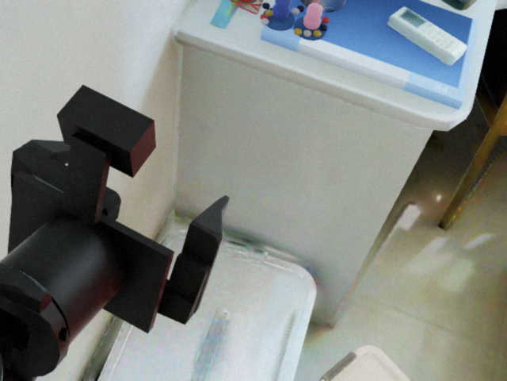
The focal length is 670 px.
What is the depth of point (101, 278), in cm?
36.2
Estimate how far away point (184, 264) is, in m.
0.394
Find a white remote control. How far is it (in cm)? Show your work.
Location: (405, 19)
Endpoints: (392, 14), (460, 57)
Size in pixels = √((460 - 392)² + (57 - 14)²) = 80 px
Actual size ≈ 12.2 cm
Distance = focal length · actual size / size in pixels = 670 · 12.2 / 80 = 102.2 cm
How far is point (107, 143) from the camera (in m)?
0.325
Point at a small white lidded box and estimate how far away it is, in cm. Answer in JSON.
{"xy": [348, 359], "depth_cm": 139.3}
